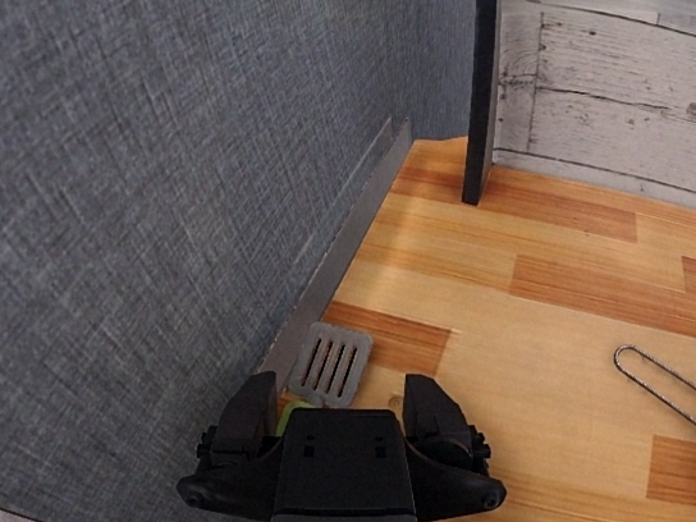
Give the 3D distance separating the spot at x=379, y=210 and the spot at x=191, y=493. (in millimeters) 208 mm
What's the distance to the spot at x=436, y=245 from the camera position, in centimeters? 26.3 cm
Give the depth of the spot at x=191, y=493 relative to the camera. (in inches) 4.8 in
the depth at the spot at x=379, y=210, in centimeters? 29.0 cm
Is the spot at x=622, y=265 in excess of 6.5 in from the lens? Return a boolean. true
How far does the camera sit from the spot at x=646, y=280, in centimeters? 22.4 cm
